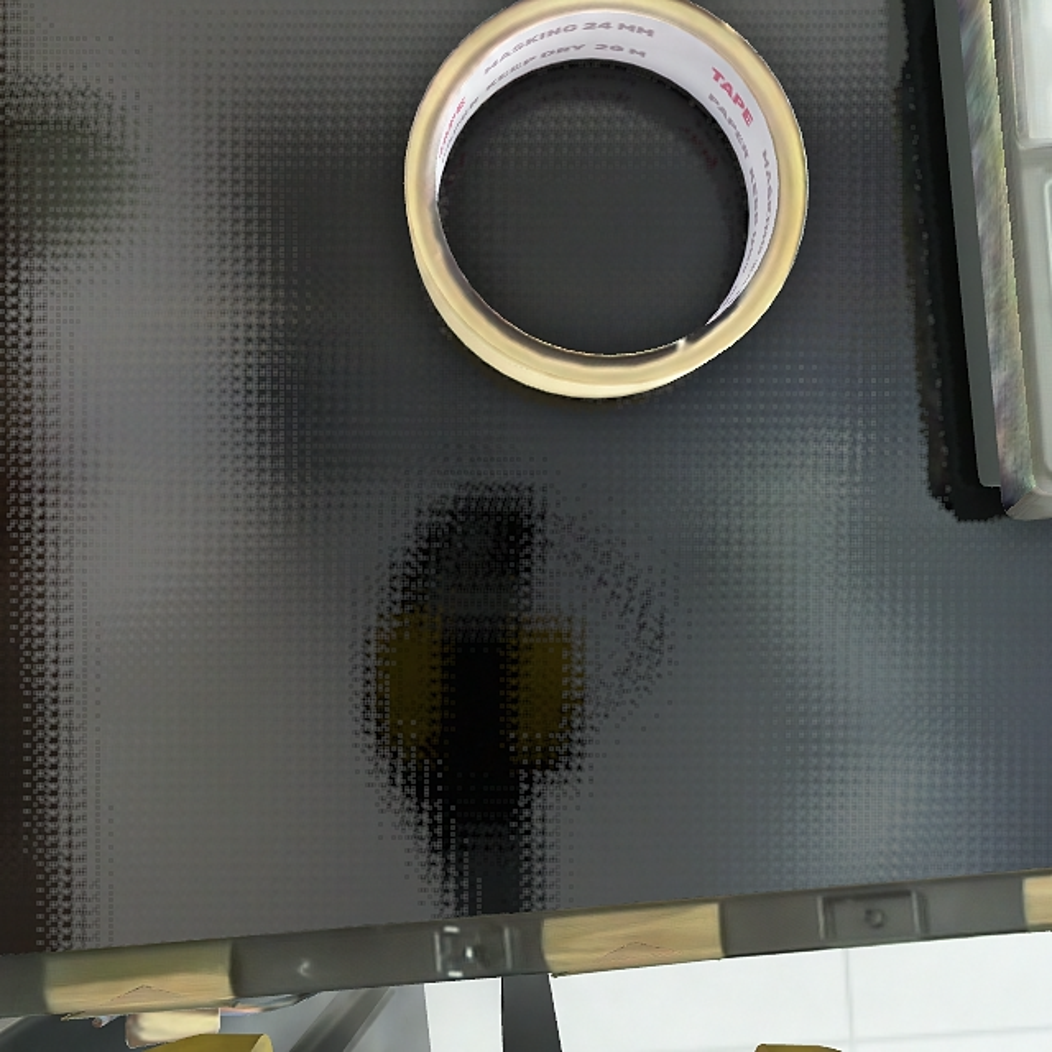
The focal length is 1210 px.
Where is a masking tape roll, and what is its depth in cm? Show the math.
Location: (768, 170)
Edges: (406, 199), (807, 199)
Span in pixels = 807 - 406 = 401 px
Real span ≈ 8.9 cm
Depth = focal length · real span / span in pixels = 1210 · 8.9 / 401 = 26.9 cm
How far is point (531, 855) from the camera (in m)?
0.295
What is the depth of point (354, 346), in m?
0.295
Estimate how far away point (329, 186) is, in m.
0.295
